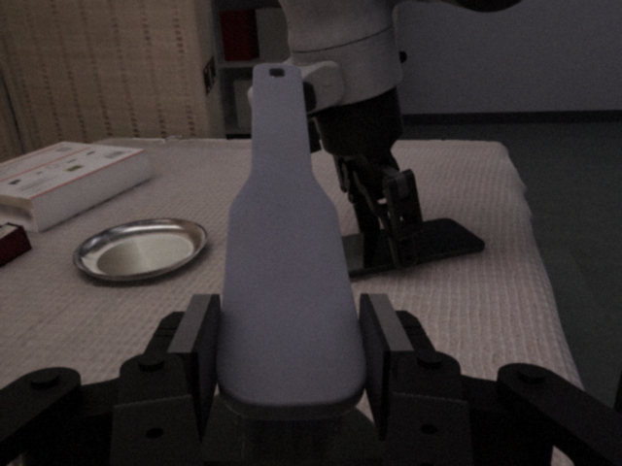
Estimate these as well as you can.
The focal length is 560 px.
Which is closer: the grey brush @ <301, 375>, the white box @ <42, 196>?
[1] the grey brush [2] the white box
[1]
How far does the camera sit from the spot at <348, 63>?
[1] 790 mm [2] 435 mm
[2]
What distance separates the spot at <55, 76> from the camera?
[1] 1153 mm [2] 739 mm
[1]
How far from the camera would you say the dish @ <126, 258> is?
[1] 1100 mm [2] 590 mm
[2]
